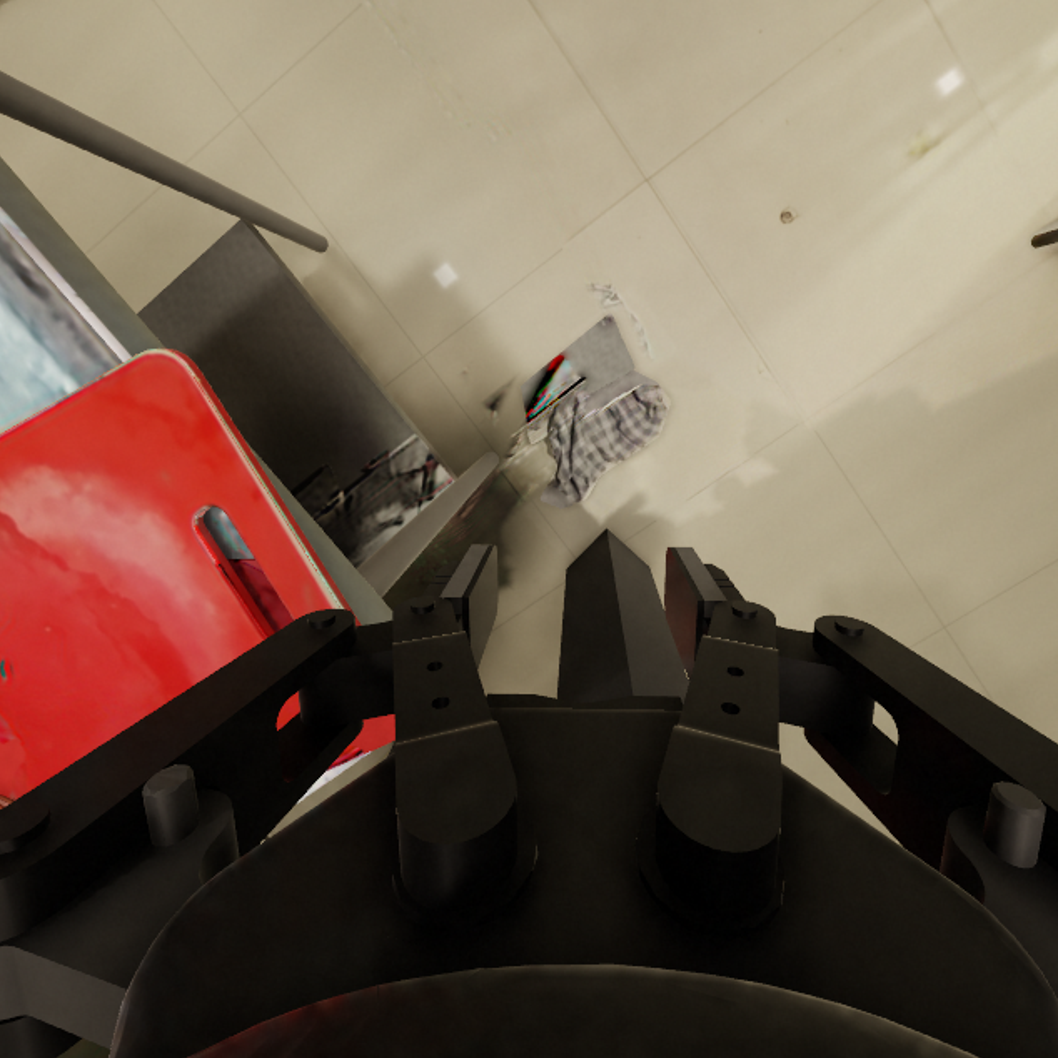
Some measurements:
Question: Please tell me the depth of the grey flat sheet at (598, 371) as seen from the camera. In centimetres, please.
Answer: 114.4 centimetres

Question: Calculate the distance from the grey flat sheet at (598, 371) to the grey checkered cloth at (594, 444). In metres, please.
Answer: 0.165 metres

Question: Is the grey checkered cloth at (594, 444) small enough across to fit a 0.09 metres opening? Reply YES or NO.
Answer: NO

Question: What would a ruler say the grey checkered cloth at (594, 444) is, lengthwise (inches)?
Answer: 11.9 inches

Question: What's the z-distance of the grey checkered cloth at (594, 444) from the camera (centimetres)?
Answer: 117.5 centimetres

